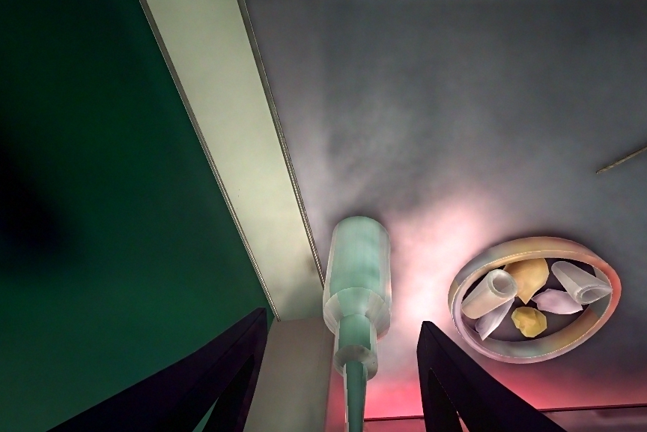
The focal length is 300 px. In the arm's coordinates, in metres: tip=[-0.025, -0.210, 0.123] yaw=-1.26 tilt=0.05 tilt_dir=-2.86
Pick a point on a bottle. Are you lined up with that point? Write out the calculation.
Bottle: at (357, 263)
Going straight down, the gripper lands at: (348, 231)
Error right in the image ≈ 0.004 m
Error up in the image ≈ 0.012 m (measured in the arm's xy plane; from this camera angle, the point appears below the landing spot)
Image right, in the arm's axes = (cos(yaw), sin(yaw)) = (cos(-1.26), sin(-1.26)) = (0.306, -0.952)
Image up, in the arm's axes = (-sin(yaw), cos(yaw)) = (0.952, 0.306)
Move = error right × image right + error up × image up = 0.004 × (0.306, -0.952) + 0.012 × (0.952, 0.306) = (0.013, 0.000) m
Target = tip + move = (-0.025, -0.210) + (0.013, 0.000) = (-0.012, -0.210) m
Length of the move = √(0.013² + 0.000²) = 0.013 m
Lined up (within 0.02 m)? 0.013 < 0.02, so yes
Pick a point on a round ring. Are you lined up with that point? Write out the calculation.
Round ring: at (522, 247)
Going straight down, the gripper lands at: (348, 231)
Error right in the image ≈ 0.089 m
Error up in the image ≈ 0.003 m
Image right, in the arm's axes = (cos(yaw), sin(yaw)) = (cos(-1.26), sin(-1.26)) = (0.306, -0.952)
Image up, in the arm's axes = (-sin(yaw), cos(yaw)) = (0.952, 0.306)
Move = error right × image right + error up × image up = 0.089 × (0.306, -0.952) + 0.003 × (0.952, 0.306) = (0.030, -0.084) m
Target = tip + move = (-0.025, -0.210) + (0.030, -0.084) = (0.005, -0.294) m
Length of the move = √(0.030² + (-0.084)²) = 0.089 m
Lined up (within 0.02 m)? 0.089 ≥ 0.02, so no
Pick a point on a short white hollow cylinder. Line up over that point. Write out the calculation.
Short white hollow cylinder: at (495, 282)
Going straight down, the gripper lands at: (348, 231)
Error right in the image ≈ 0.080 m
Error up in the image ≈ -0.017 m
Image right, in the arm's axes = (cos(yaw), sin(yaw)) = (cos(-1.26), sin(-1.26)) = (0.306, -0.952)
Image up, in the arm's axes = (-sin(yaw), cos(yaw)) = (0.952, 0.306)
Move = error right × image right + error up × image up = 0.080 × (0.306, -0.952) + (-0.017) × (0.952, 0.306) = (0.008, -0.081) m
Target = tip + move = (-0.025, -0.210) + (0.008, -0.081) = (-0.017, -0.291) m
Length of the move = √(0.008² + (-0.081)²) = 0.081 m
Lined up already (within 0.02 m)? 0.081 ≥ 0.02, so no
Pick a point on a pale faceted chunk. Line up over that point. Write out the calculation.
Pale faceted chunk: at (565, 299)
Going straight down, the gripper lands at: (348, 231)
Error right in the image ≈ 0.126 m
Error up in the image ≈ -0.032 m
Image right, in the arm's axes = (cos(yaw), sin(yaw)) = (cos(-1.26), sin(-1.26)) = (0.306, -0.952)
Image up, in the arm's axes = (-sin(yaw), cos(yaw)) = (0.952, 0.306)
Move = error right × image right + error up × image up = 0.126 × (0.306, -0.952) + (-0.032) × (0.952, 0.306) = (0.008, -0.130) m
Target = tip + move = (-0.025, -0.210) + (0.008, -0.130) = (-0.017, -0.340) m
Length of the move = √(0.008² + (-0.130)²) = 0.130 m
Lined up already (within 0.02 m)? 0.130 ≥ 0.02, so no
